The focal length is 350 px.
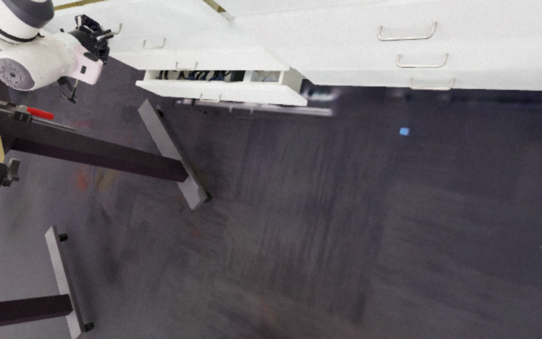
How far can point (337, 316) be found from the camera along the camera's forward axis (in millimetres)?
1116

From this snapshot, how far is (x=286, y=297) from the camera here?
1.223 m

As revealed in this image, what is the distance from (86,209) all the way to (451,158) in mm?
1844

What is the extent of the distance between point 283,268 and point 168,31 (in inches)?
32.99

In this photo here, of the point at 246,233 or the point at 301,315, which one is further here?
the point at 246,233

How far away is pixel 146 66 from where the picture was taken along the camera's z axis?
1.416 metres

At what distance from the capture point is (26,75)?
703mm

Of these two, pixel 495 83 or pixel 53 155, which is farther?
pixel 53 155

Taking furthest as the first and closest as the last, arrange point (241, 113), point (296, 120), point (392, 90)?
1. point (241, 113)
2. point (296, 120)
3. point (392, 90)

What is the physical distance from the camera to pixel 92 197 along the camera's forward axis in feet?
6.482

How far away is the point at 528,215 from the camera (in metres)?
0.899

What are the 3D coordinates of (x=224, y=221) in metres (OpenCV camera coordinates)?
(-0.186, 0.210, 1.432)

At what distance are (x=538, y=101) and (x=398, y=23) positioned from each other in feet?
1.754

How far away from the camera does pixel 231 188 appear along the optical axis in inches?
56.85

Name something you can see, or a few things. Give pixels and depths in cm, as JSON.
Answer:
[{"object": "drawer", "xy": [426, 75], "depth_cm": 89.8}]

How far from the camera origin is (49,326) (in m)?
1.974

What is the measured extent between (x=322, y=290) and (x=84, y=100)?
6.225ft

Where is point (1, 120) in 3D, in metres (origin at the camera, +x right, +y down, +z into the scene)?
(-0.716, -0.129, 0.942)
